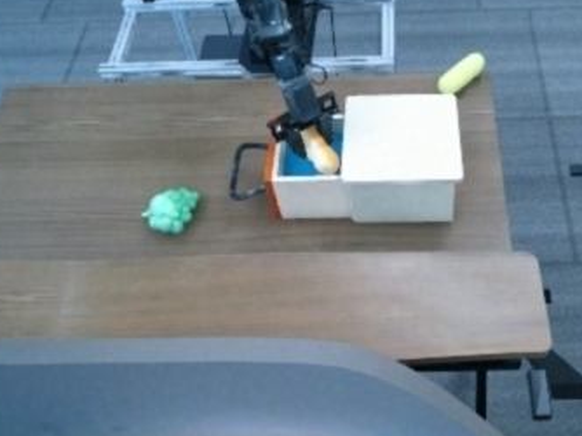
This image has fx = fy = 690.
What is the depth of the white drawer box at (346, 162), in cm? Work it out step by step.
True span: about 16.7 cm
Opposite edges: (346, 97), (346, 218)
Span in pixels = 218 - 97 = 121 px
Depth = focal length * true span / span in pixels = 690 * 16.7 / 121 = 95.2 cm
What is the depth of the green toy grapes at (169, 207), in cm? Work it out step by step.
True span: about 5.7 cm
Opposite edges: (151, 200), (191, 217)
Span in pixels = sqrt((191 - 151)^2 + (217 - 200)^2) = 43 px
Depth = focal length * true span / span in pixels = 690 * 5.7 / 43 = 91.5 cm
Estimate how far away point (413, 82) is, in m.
1.12
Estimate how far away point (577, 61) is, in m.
2.18
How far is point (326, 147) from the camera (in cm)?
91.5
